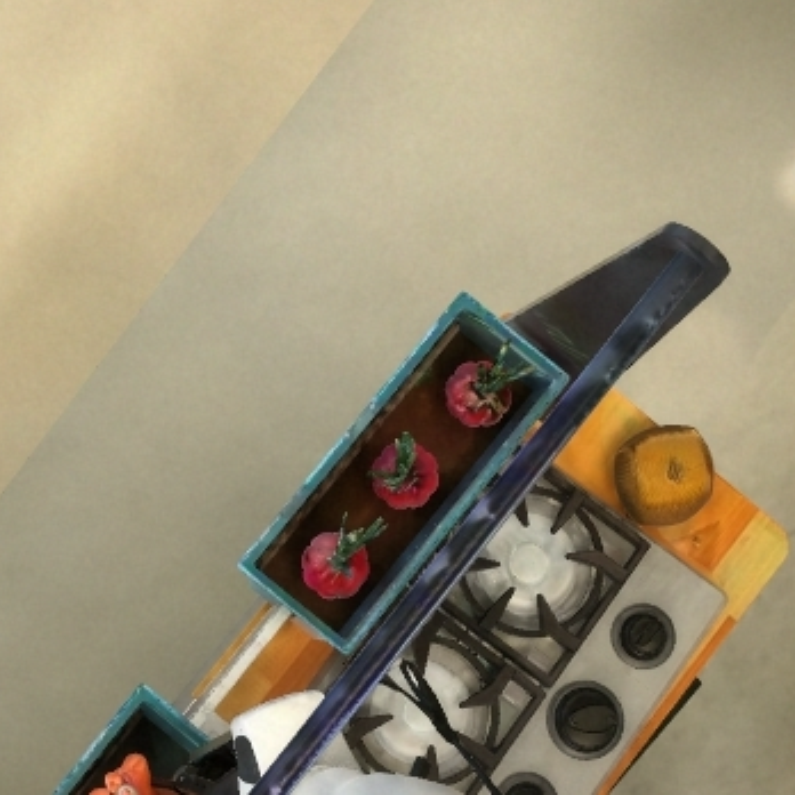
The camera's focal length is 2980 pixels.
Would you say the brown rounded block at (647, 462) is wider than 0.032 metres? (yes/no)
yes
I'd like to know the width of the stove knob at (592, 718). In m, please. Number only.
0.05
